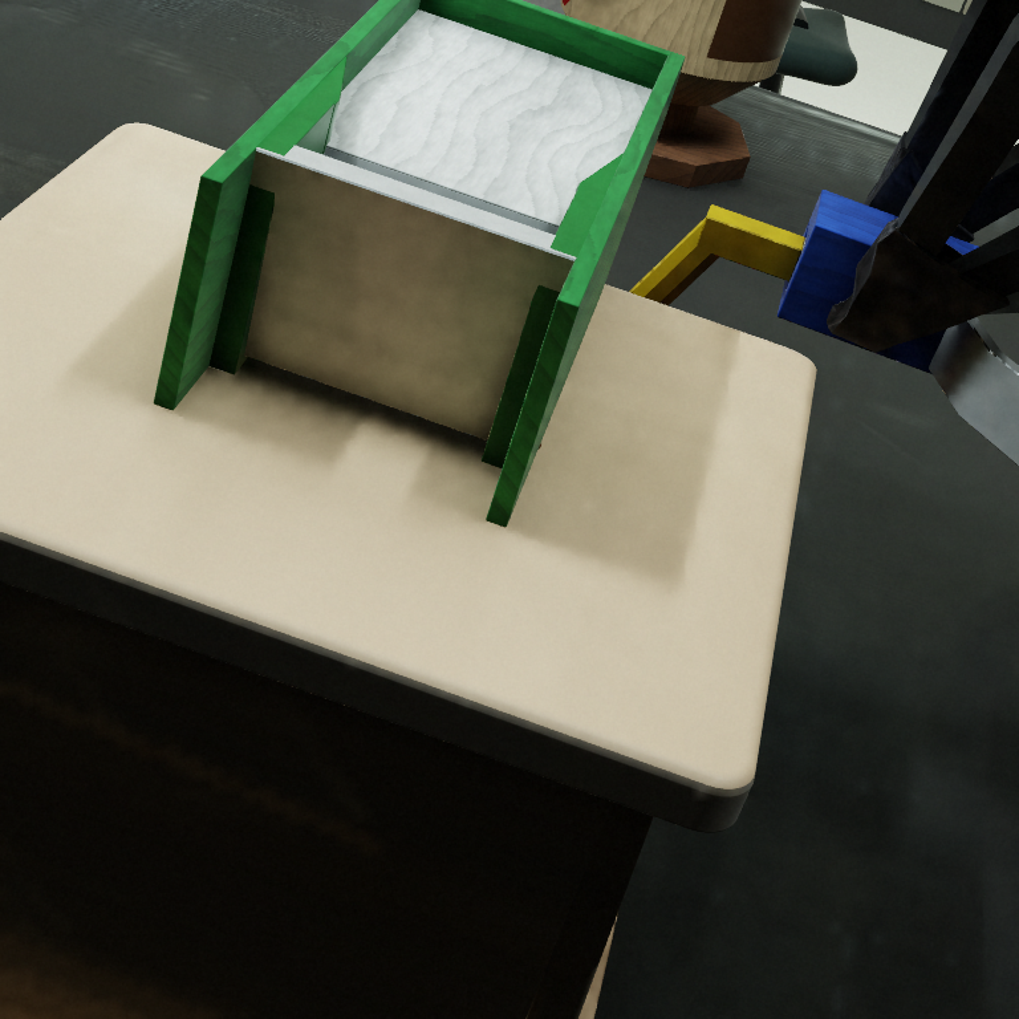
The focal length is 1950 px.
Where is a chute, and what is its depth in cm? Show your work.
Position in the image: (450, 293)
Edge pixels: (217, 159), (601, 294)
Apparent size = sqrt((601 - 217)**2 + (294 - 159)**2) = 407 px
Real size ~ 6.2 cm
Distance from the camera = focal length * real size / apparent size = 1950 * 6.2 / 407 = 29.7 cm
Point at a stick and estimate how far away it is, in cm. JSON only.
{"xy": [750, 238], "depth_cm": 42.3}
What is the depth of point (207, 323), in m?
0.31
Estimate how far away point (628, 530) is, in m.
0.32
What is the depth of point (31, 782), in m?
0.30
